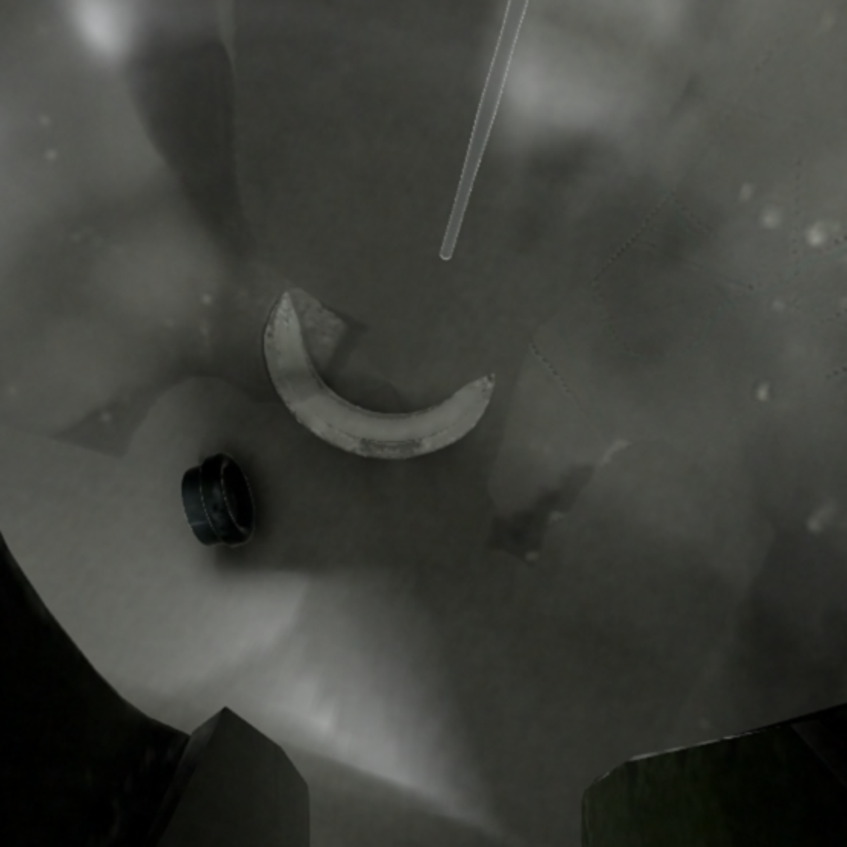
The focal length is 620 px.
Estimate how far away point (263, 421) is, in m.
0.195
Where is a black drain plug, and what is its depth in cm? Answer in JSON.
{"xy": [218, 516], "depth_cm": 16.4}
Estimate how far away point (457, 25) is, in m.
0.190
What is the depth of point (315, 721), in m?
0.180
